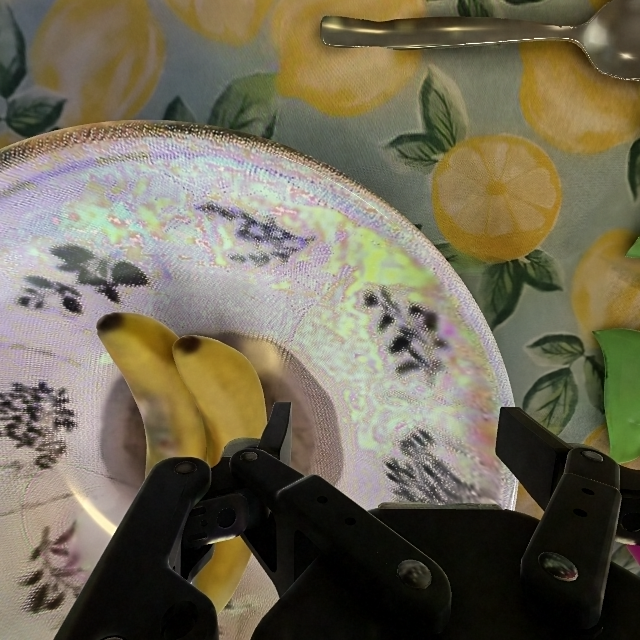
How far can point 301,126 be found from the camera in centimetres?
21.9

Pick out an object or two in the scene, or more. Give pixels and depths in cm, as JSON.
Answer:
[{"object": "silver spoon", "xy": [616, 43], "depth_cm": 21.1}]

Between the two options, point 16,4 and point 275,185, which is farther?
point 16,4

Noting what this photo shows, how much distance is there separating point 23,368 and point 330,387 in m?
0.180

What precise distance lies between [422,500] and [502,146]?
0.700 ft

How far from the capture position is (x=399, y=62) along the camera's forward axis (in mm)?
209

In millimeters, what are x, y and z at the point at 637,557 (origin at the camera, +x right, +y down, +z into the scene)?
(214, 160, 254)

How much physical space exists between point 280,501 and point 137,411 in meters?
0.185

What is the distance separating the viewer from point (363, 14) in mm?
206

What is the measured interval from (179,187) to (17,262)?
0.308 feet

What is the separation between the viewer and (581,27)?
201 millimetres

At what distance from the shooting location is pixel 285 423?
0.442 feet

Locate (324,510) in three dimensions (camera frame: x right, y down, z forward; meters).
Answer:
(0.001, 0.041, 0.081)

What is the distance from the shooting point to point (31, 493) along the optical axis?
0.234 metres

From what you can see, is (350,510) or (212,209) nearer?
(350,510)

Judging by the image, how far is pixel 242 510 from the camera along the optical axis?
0.344 ft

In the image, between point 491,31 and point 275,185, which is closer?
point 275,185

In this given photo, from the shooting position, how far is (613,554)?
0.889 feet
